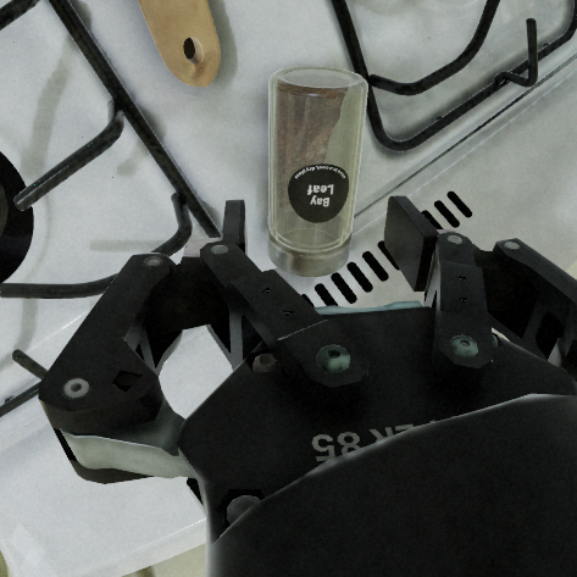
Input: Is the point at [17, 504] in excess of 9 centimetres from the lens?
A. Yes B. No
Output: A
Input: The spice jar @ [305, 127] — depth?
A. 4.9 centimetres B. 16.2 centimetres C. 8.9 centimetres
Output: B
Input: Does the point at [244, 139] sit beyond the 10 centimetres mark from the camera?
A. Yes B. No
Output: A
